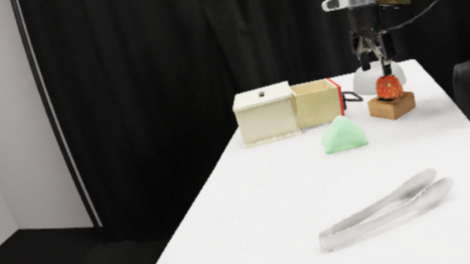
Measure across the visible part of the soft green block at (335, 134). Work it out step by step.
Actual size ≈ 9.4 cm
Opposite edges: (321, 138), (361, 128)
Apparent size = √((361 - 321)² + (138 - 128)²) = 41 px
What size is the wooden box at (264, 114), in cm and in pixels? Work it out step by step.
Actual size ≈ 13.9 cm
Opposite edges: (237, 122), (291, 108)
Apparent size = √((291 - 237)² + (122 - 108)²) = 56 px
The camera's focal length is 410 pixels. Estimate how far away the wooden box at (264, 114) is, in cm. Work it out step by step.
Distance = focal length × actual size / apparent size = 410 × 13.9 / 56 = 101.8 cm
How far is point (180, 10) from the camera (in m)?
1.72
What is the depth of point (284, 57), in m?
1.70
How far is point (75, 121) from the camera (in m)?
2.02
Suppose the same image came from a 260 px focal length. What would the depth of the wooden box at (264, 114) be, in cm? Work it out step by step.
Distance = focal length × actual size / apparent size = 260 × 13.9 / 56 = 64.5 cm
